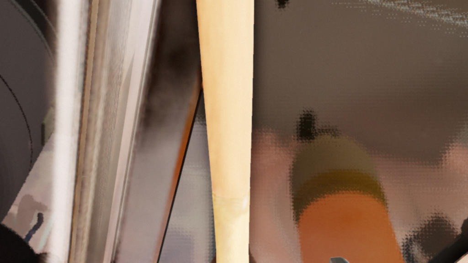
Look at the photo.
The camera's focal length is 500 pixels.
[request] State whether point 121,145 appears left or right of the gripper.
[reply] left
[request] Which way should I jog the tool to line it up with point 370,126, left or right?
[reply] right
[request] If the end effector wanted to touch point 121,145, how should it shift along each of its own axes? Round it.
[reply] 8 cm left, 10 cm down and 24 cm forward
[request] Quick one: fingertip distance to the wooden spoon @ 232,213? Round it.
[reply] approx. 8 cm
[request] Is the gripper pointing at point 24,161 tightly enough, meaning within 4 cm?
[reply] no
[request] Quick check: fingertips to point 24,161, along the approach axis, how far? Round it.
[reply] approx. 6 cm
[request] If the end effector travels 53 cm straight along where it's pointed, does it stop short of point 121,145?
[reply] no
